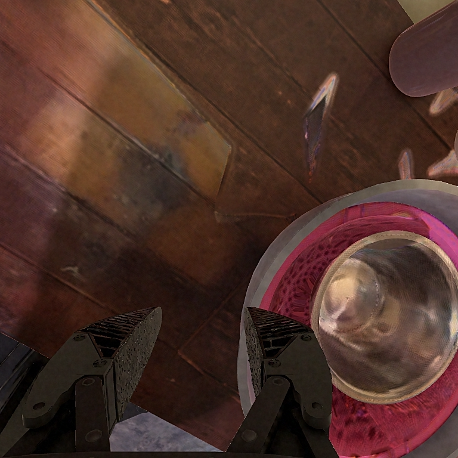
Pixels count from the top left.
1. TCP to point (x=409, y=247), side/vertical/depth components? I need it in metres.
right 0.212, then up 0.002, then forward 0.160
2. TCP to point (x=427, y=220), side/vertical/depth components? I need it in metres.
right 0.220, then up 0.034, then forward 0.145
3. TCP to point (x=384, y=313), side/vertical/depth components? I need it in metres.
right 0.214, then down 0.094, then forward 0.205
